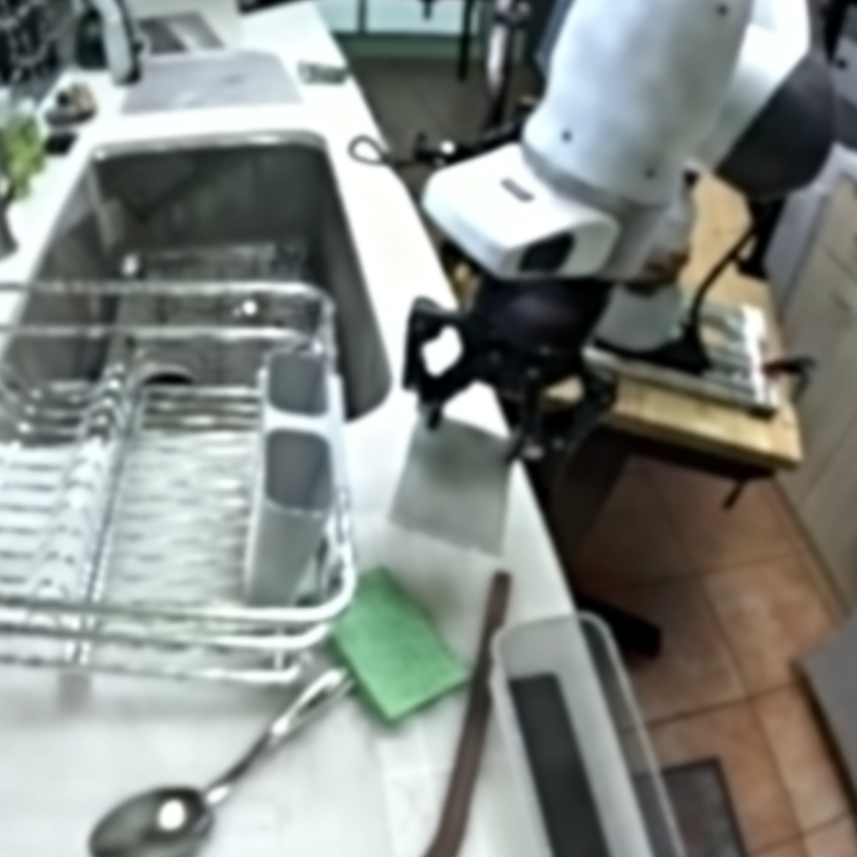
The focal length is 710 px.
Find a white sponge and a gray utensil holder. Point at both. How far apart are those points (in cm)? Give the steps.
White sponge: pixel (440, 499), depth ~ 43.6 cm
Gray utensil holder: pixel (309, 475), depth ~ 47.4 cm
Difference in the image plane ~ 8.3 cm
Depth difference = 47.4 - 43.6 = 3.8 cm
Straight-line distance = sqrt(difference in the image plane**2 + depth difference**2) = sqrt(8.3**2 + 3.8**2) = 9.1 cm
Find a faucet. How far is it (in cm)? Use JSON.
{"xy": [114, 19], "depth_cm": 67.8}
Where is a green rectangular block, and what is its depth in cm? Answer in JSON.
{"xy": [378, 655], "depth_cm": 45.1}
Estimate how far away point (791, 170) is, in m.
0.323
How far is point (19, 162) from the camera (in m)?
0.936
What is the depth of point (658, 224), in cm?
32.2
